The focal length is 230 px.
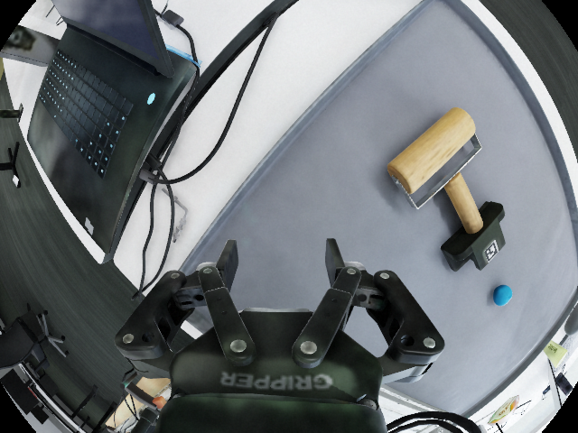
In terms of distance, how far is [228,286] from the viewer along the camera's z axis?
138 millimetres

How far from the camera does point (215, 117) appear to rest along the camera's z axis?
248mm

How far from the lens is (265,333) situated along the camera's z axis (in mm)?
85

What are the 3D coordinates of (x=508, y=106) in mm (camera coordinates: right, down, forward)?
(332, -165, 202)

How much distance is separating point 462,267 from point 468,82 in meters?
0.261

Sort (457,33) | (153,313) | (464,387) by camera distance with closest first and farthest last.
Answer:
(153,313)
(457,33)
(464,387)

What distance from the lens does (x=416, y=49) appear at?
0.206 meters

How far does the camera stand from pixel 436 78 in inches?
8.36

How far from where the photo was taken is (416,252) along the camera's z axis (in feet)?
0.846

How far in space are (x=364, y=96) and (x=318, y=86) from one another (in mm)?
54

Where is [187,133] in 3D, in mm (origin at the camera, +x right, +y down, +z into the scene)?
(-127, -104, 254)

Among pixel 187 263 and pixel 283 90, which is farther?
pixel 187 263

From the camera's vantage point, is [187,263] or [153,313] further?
[187,263]

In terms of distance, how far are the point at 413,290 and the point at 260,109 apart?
11.95 inches

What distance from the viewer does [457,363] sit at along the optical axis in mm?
294

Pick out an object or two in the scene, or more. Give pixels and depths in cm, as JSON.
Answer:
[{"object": "cable", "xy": [274, 15], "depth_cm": 20.8}, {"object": "black laptop", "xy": [83, 83], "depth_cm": 20.4}]

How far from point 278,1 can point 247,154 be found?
8.35 inches

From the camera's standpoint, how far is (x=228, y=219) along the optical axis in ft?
0.874
